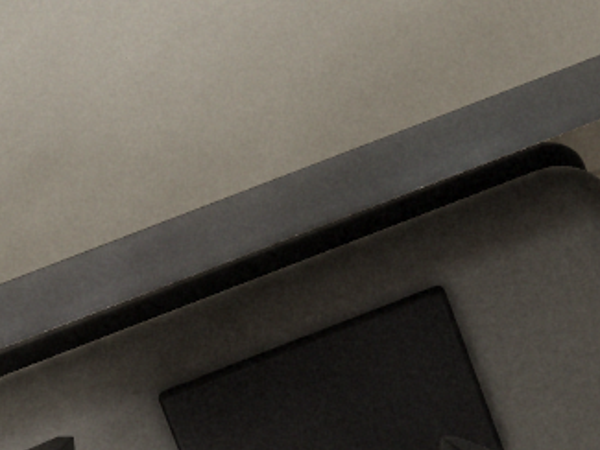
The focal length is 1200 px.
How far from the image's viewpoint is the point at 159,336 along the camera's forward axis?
791 millimetres

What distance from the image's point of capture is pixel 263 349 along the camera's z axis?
782 mm

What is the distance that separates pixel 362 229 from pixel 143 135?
2.236 ft

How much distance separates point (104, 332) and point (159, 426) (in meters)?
0.109

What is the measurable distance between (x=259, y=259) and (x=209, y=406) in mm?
139

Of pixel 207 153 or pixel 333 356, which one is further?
pixel 333 356

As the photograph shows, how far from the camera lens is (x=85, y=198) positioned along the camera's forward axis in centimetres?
19.5

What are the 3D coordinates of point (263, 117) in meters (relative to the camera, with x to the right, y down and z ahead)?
(-0.006, -0.018, 0.196)

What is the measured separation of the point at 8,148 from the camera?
19.3 centimetres

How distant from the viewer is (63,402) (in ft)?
2.550

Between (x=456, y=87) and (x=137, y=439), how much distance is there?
0.619 m

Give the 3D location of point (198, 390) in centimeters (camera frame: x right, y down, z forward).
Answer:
(-6.6, 10.7, 77.3)

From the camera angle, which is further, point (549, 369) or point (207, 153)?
point (549, 369)

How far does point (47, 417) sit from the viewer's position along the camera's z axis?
0.775 meters

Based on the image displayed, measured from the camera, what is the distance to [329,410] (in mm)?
783

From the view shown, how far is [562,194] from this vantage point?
2.621 feet

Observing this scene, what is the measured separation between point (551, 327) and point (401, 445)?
0.410 feet

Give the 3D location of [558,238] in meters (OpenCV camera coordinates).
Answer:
(0.168, 0.009, 0.792)

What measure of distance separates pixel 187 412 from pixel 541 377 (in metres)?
0.234

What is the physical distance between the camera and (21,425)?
77.5 cm
